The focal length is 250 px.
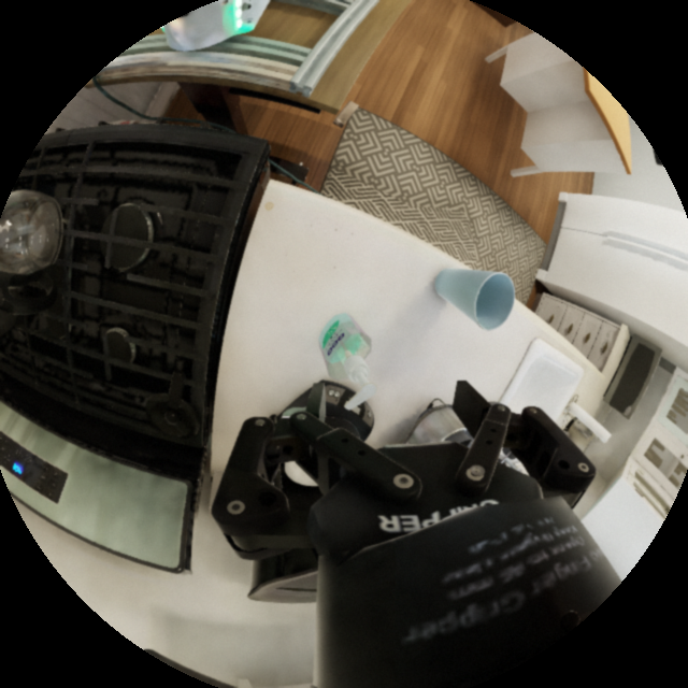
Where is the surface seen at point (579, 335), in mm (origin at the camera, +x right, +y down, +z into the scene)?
(1676, -57, 1236)

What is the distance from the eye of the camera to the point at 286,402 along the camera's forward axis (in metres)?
0.452

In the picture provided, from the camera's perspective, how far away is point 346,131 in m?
0.959

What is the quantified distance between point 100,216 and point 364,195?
116.0cm

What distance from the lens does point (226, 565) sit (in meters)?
0.327

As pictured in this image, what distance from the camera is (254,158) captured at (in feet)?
0.822

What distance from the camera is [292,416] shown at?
0.110m

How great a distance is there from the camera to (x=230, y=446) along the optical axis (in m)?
0.467

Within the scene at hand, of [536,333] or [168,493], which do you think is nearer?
[168,493]

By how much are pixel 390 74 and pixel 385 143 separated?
0.516 metres

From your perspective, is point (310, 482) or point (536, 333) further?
point (536, 333)

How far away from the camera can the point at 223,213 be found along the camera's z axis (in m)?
0.274

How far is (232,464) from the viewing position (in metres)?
0.076

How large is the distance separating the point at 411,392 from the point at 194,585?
609mm

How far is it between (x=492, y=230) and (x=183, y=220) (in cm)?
173.7

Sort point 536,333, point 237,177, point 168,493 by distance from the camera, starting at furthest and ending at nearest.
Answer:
1. point 536,333
2. point 168,493
3. point 237,177

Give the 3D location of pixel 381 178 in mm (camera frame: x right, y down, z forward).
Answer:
(192, -856, 1107)
